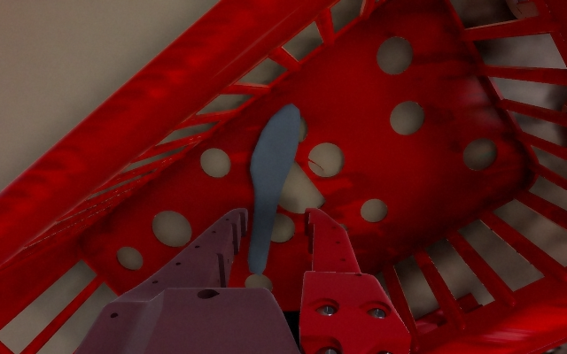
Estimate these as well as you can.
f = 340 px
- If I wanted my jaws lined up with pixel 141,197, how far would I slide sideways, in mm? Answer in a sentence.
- Compared with the fingertips, pixel 141,197 sits off to the side by 66 mm to the left.
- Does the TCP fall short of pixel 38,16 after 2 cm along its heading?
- yes
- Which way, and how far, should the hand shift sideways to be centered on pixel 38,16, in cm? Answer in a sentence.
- The left/right displacement of pixel 38,16 relative to the tool tip is 10.1 cm to the left.
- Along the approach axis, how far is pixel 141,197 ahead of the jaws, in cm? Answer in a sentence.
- Along the tool axis, pixel 141,197 sits beyond the tool tip by 1.7 cm.
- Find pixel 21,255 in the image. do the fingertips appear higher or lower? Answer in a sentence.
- The fingertips are higher in the image.
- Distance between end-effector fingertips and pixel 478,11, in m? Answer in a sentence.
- The Euclidean distance from the gripper fingertips to pixel 478,11 is 0.110 m.
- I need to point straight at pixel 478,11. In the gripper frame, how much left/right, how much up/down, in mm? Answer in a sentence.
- The gripper should go 76 mm to the right and 78 mm up.
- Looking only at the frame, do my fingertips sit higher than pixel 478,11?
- No.
